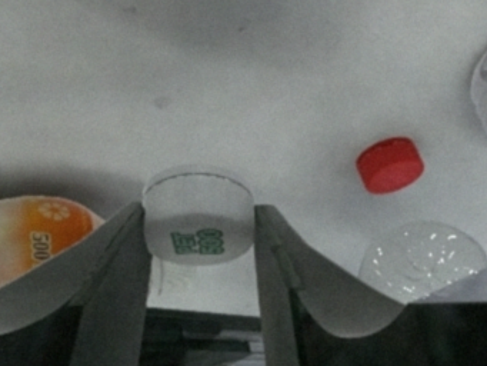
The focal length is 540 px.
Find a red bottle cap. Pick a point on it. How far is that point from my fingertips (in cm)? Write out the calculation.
Where the fingertips would meet: pixel (197, 200), depth ~ 14.1 cm
Red bottle cap: pixel (389, 170), depth ~ 26.1 cm
Ahead = object depth - fingertip depth = 26.1 - 14.1 = 12.0 cm
Right of the fingertips ~ 8.5 cm
Down from the fingertips ~ -0.9 cm
Distance = sqrt(ahead**2 + right**2 + down**2) = sqrt(12.0**2 + 8.5**2 + (-0.9)**2) = 14.7 cm
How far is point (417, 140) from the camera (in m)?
0.272
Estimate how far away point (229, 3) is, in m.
0.172
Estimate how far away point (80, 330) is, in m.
0.080
